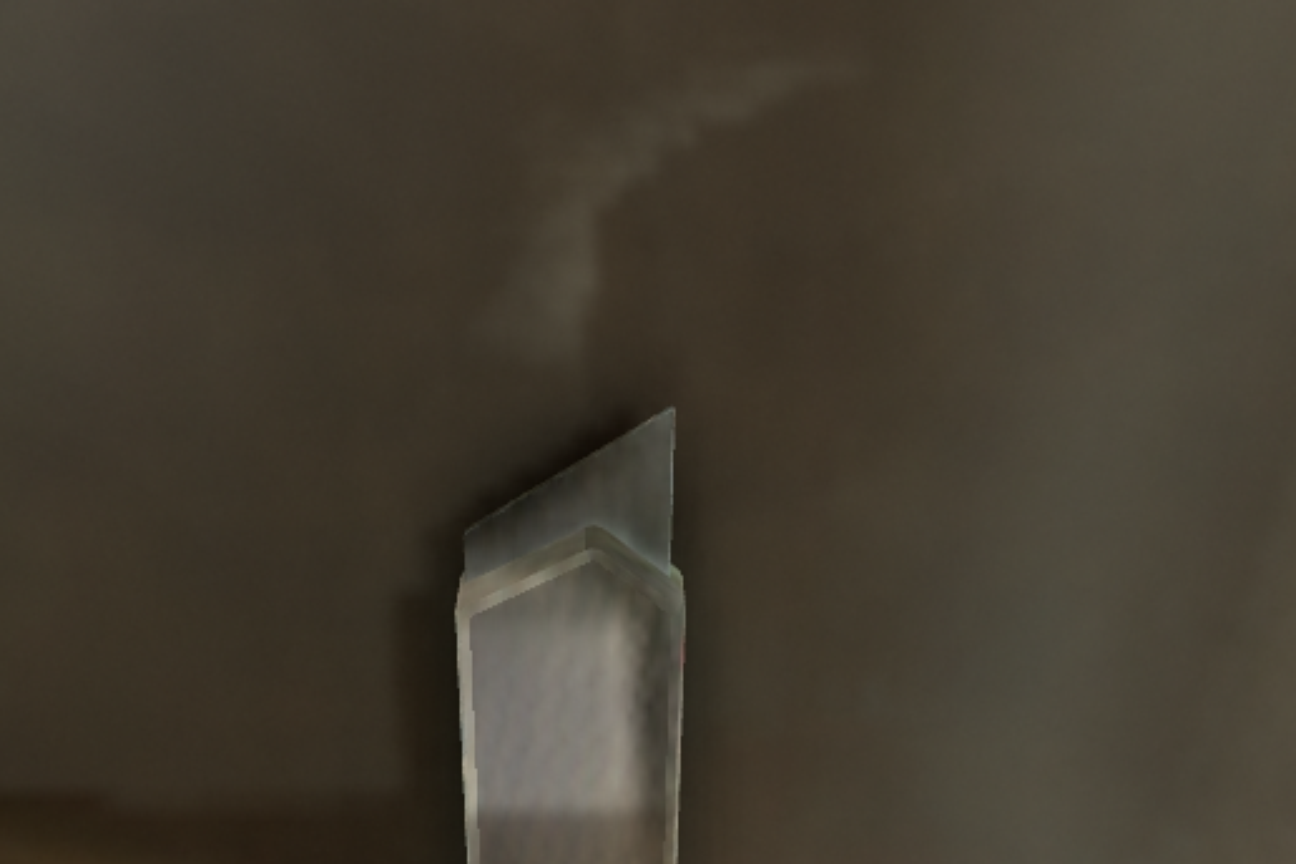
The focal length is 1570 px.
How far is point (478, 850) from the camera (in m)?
0.136
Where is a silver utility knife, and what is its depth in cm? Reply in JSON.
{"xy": [561, 681], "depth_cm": 12.7}
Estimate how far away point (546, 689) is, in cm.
12.8
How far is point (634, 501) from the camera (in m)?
0.123
